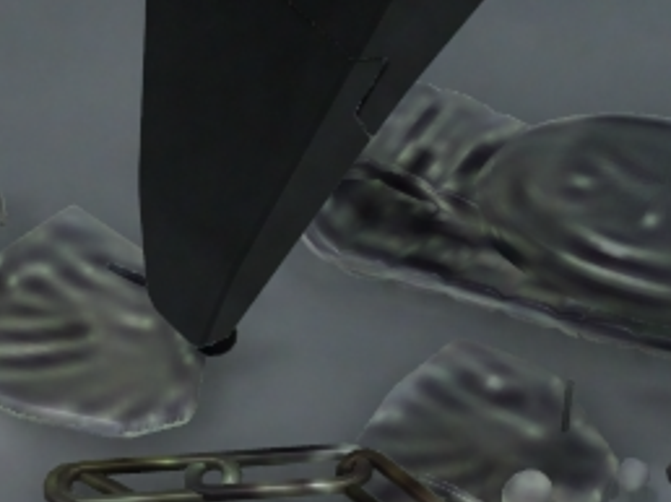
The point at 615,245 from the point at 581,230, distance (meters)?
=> About 0.005 m, straight-line.
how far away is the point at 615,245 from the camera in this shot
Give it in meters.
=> The point at 615,245 sits about 0.724 m away.
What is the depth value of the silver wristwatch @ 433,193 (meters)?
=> Maybe 0.736 m.
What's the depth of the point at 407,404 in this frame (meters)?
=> Estimated at 0.721 m.
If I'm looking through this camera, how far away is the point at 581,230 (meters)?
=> 0.726 m or so.
